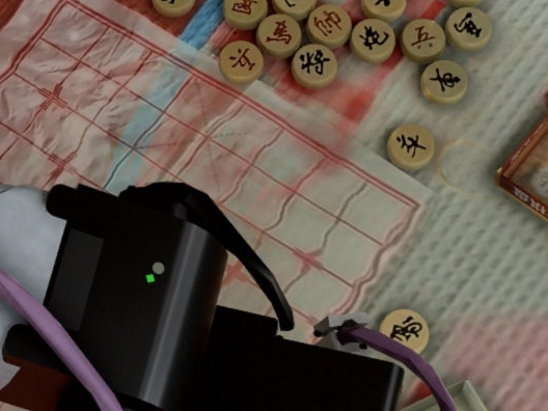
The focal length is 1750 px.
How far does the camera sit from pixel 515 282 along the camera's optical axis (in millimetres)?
979

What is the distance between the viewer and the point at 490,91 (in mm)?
1026

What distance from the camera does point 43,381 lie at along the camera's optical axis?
0.585 m

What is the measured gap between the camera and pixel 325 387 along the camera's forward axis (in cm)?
64.0

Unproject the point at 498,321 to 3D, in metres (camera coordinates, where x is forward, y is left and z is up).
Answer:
(0.969, -0.123, -0.063)

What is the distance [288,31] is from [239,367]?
417mm

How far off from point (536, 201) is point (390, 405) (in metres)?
0.363

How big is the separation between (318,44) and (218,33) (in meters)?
0.060

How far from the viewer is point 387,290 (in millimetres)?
975

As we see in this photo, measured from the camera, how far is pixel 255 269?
0.646 metres

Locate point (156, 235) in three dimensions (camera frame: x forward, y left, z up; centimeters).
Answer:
(59.9, 4.0, -1.0)

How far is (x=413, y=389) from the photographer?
0.952 meters

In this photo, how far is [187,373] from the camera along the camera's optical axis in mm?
596

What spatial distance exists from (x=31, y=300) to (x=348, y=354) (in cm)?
13.4

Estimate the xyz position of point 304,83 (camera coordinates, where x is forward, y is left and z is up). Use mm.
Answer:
(1017, -18, 71)

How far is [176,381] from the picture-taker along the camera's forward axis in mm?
590
